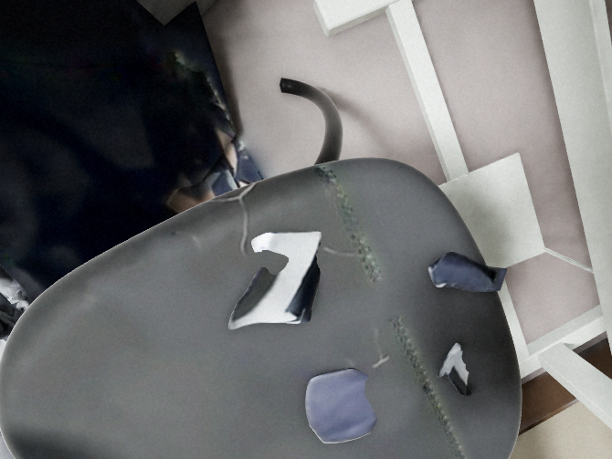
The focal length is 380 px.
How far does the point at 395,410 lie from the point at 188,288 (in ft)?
0.710

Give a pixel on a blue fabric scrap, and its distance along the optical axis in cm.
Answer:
(453, 271), 30.3 cm

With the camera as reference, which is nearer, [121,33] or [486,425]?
[486,425]

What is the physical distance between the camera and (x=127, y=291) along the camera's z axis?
0.310 metres

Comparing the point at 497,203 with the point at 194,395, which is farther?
the point at 497,203

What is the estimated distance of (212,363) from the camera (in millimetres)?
329

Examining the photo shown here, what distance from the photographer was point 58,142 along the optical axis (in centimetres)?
58.0

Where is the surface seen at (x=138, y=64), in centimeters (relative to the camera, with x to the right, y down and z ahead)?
(-21.3, -22.6, 66.0)

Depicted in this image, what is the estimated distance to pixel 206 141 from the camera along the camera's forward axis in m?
0.743

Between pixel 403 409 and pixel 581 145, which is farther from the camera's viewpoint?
pixel 581 145

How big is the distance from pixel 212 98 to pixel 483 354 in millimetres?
595

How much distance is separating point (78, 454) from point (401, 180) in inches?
13.56

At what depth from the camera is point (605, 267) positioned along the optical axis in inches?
21.09

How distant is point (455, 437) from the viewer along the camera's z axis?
1.146ft

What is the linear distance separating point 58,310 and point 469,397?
34.9 cm

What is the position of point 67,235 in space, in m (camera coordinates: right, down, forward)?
(-0.282, 0.017, 0.588)

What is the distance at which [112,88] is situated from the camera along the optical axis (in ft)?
2.096

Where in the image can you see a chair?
(167,449)

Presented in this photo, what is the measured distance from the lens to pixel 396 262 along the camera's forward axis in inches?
12.16
